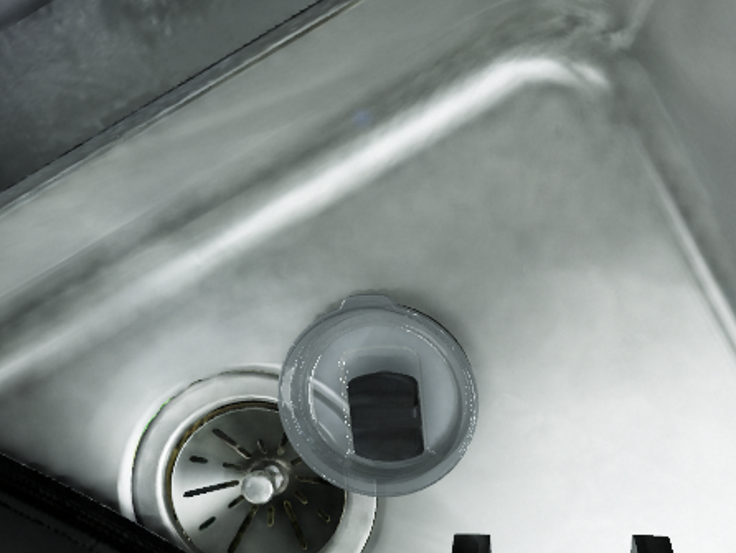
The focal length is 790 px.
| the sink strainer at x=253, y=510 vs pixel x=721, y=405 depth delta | 3 inches |
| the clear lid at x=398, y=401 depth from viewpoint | 14 inches |
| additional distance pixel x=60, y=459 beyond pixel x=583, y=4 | 4 inches |
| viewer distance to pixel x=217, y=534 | 16 inches |
